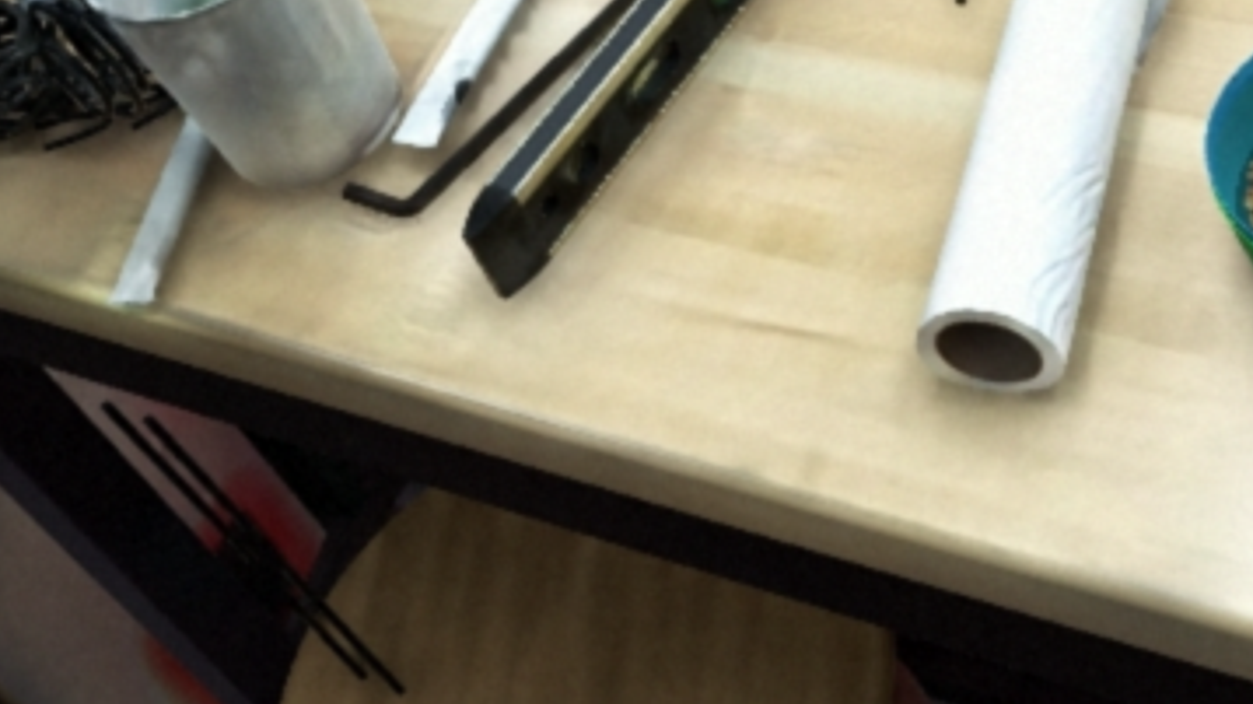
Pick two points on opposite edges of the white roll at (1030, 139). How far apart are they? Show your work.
Physical size ≈ 5.3 cm
Edges: (976, 124), (1112, 162)
Size in pixels = √((1112 − 976)² + (162 − 124)²) = 141 px
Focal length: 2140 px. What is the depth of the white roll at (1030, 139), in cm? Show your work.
Depth = focal length × physical size ÷ size in pixels = 2140 × 5.3 ÷ 141 = 80.4 cm
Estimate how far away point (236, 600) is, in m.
1.41
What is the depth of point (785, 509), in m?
0.78
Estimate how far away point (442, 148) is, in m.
0.92
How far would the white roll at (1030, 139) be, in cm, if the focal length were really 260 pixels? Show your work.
Depth = focal length × physical size ÷ size in pixels = 260 × 5.3 ÷ 141 = 9.8 cm
